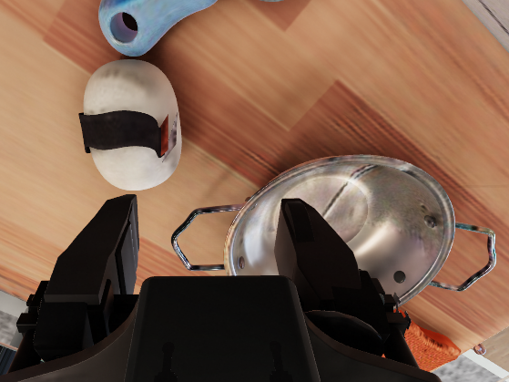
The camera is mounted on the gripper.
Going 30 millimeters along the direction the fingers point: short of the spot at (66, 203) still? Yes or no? yes
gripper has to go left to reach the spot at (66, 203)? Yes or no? yes
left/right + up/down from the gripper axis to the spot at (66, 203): 69 millimeters left; 24 millimeters down
